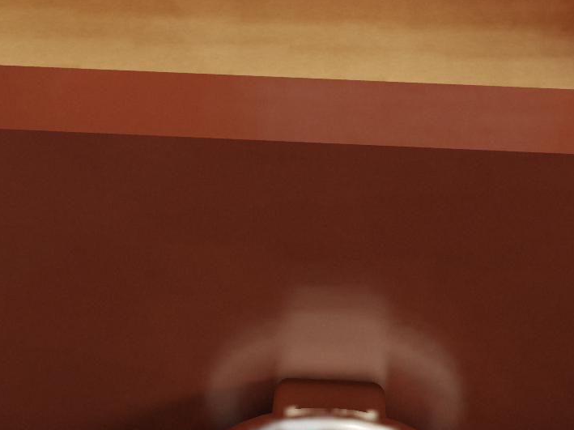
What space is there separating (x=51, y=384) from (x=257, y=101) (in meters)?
0.049

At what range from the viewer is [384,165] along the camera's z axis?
70 mm

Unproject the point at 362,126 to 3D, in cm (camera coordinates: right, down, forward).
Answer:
(0.7, -0.8, 7.1)

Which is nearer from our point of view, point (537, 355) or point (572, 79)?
point (537, 355)

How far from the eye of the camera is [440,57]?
29.9cm

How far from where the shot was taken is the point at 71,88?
7.7 cm

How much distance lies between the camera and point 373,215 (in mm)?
74

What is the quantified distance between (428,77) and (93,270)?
22.5 cm

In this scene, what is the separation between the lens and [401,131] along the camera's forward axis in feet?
0.230

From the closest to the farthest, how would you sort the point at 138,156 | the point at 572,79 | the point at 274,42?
the point at 138,156 < the point at 572,79 < the point at 274,42

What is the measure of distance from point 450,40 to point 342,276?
251mm

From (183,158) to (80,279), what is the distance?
0.022 metres

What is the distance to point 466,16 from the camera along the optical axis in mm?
327

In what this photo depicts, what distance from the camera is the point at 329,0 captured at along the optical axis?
1.116ft

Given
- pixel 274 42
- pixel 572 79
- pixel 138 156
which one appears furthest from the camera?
pixel 274 42

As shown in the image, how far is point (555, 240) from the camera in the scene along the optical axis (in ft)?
0.243

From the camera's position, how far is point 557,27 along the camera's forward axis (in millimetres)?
318

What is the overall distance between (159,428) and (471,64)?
23.0 cm

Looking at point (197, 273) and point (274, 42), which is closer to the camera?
point (197, 273)

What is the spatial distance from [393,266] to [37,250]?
0.125 ft

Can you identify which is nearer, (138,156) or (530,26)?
(138,156)

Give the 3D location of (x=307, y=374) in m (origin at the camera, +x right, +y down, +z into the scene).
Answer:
(0.003, 0.020, 0.092)

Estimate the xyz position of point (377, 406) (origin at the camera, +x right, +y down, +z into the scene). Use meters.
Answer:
(0.011, 0.023, 0.089)
